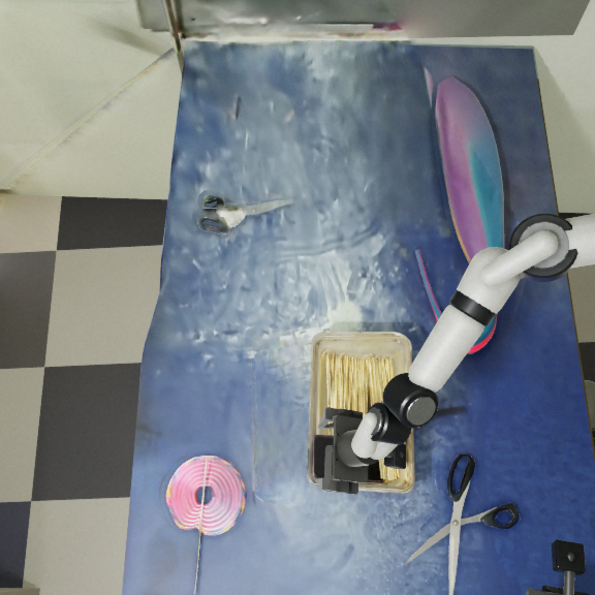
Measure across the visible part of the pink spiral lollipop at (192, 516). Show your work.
Real span ≈ 12.2 cm
Edge pixels: (166, 501), (221, 533)
Apparent span = √((221 - 166)² + (533 - 501)²) = 64 px
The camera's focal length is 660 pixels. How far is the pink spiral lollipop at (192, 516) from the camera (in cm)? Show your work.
Distance = focal length × real span / apparent span = 660 × 12.2 / 64 = 125.8 cm
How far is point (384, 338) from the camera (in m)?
1.258
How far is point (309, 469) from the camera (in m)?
1.164
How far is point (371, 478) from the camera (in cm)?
121.5
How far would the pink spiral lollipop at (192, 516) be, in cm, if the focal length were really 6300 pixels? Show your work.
Distance = focal length × real span / apparent span = 6300 × 12.2 / 64 = 1200.9 cm
